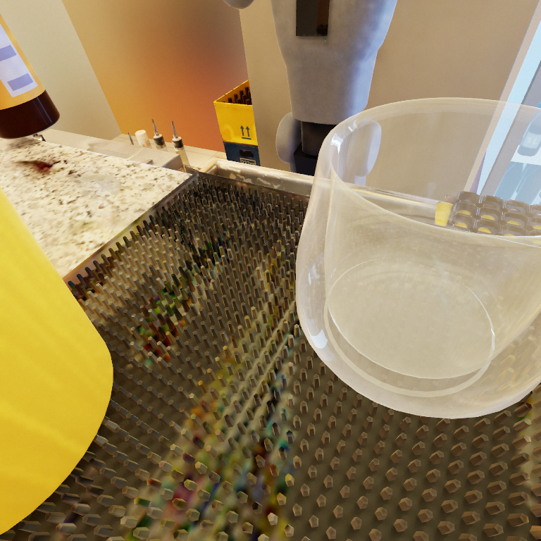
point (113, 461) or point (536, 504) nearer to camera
point (536, 504)
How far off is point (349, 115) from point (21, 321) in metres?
about 0.81 m
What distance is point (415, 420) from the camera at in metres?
about 0.13 m
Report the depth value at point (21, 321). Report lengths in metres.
about 0.09 m
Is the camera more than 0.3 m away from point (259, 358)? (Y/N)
N
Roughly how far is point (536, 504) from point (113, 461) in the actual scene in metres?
about 0.15 m
